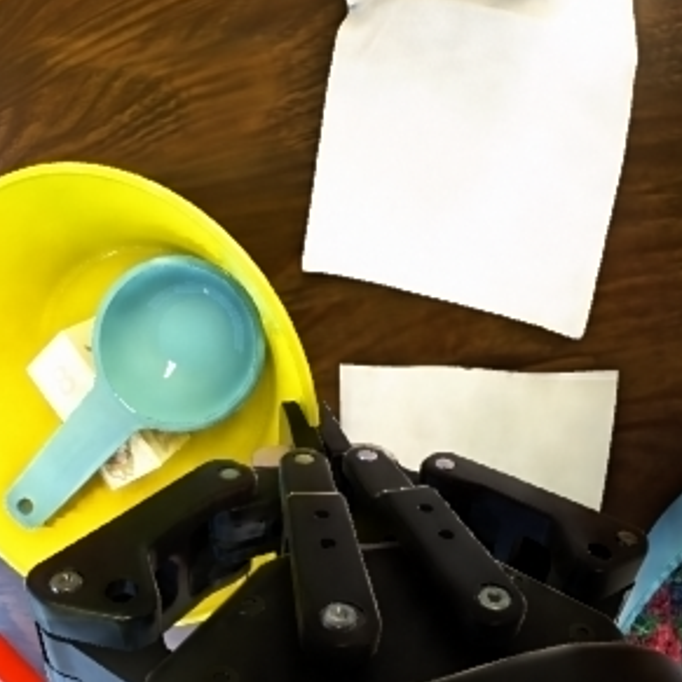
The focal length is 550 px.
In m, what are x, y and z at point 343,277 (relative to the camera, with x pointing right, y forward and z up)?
(0.001, 0.231, 0.026)

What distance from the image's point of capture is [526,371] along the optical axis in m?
0.23

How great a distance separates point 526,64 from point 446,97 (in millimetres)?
35

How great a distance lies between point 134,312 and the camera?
0.20 metres

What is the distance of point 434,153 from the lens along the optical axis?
8.17 inches

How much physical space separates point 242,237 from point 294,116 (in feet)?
0.19

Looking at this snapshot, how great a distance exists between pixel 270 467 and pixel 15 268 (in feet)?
0.47

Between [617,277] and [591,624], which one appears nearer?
[591,624]

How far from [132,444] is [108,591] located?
133 mm

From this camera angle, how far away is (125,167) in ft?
0.76

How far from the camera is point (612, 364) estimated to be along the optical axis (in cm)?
22.2

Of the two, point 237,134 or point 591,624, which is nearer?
point 591,624

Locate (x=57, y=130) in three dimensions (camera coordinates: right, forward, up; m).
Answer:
(-0.131, 0.231, 0.108)

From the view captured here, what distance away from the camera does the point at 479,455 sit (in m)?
0.24

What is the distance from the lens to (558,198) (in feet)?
0.68

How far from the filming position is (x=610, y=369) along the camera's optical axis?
223 millimetres

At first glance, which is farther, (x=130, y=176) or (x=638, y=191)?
(x=638, y=191)
